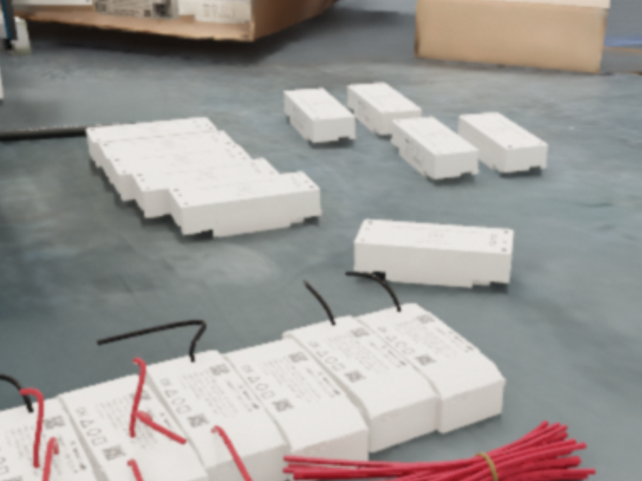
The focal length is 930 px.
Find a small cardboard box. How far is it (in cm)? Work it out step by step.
Position in the image: (502, 27)
Edges: (415, 21), (604, 34)
Apparent span = √((604 - 415)² + (34 - 21)²) = 189 px
Actual span ≈ 21.5 cm
Distance from the camera = focal length · actual span / apparent span = 930 · 21.5 / 189 = 105.8 cm
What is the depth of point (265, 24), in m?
1.032
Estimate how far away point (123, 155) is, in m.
0.681
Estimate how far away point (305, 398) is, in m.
0.411
